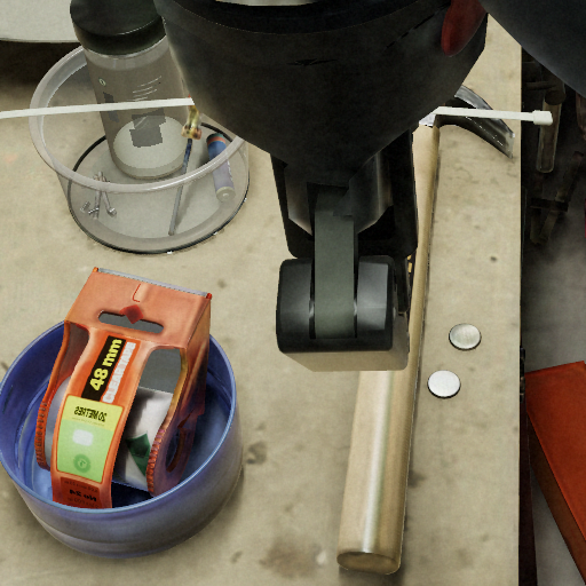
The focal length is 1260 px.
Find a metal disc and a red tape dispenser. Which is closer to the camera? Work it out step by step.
Metal disc: pixel (441, 379), depth: about 59.8 cm
Red tape dispenser: pixel (118, 402), depth: about 52.7 cm
Comparison: 52.7 < 59.8
Answer: red tape dispenser
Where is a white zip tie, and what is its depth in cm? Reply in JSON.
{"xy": [87, 109], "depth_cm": 63.7}
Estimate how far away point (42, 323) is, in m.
0.638
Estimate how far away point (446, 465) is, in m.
0.573
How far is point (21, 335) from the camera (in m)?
0.634
